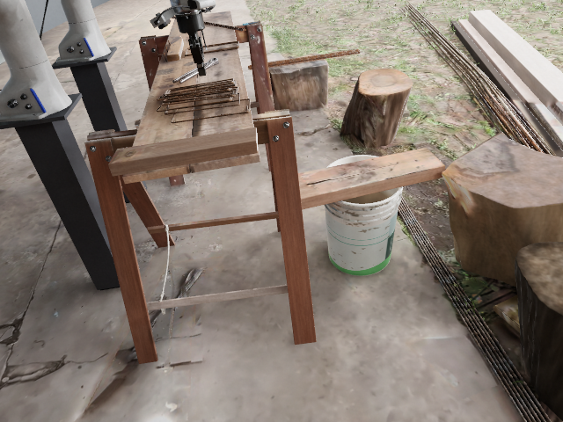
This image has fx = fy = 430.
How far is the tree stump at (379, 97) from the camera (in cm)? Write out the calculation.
Real span ≈ 47.2 cm
Endpoints: (363, 147), (389, 68)
Apparent span = √((389 − 363)² + (147 − 68)²) = 83 px
Depth = focal length × real span / apparent span = 430 × 47.2 / 83 = 244.5 cm
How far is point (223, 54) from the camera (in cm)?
165.6
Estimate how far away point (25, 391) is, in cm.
140.9
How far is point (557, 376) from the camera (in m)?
1.15
